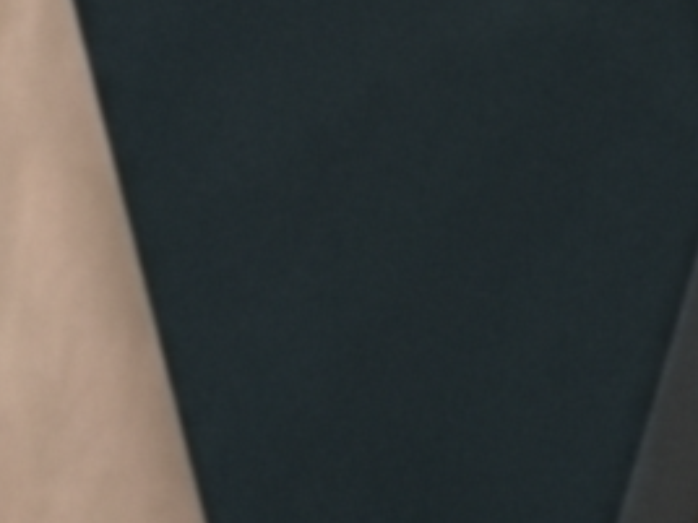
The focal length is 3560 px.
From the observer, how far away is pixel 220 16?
0.889ft

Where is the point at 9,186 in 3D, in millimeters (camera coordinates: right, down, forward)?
(-30, -7, 317)

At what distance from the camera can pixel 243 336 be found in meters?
0.27

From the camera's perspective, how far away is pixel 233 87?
0.885ft

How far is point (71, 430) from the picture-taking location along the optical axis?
30.3 cm

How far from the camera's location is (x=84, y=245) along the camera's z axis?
1.024 feet

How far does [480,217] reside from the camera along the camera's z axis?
265mm

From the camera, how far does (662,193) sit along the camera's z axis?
26.4 cm

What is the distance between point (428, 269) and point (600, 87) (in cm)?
1.9

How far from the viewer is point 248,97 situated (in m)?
0.27

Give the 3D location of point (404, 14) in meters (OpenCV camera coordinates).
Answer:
(0.004, -0.019, 0.268)

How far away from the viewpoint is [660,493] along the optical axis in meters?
0.27

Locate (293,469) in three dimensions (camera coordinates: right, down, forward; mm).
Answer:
(-4, 15, 263)
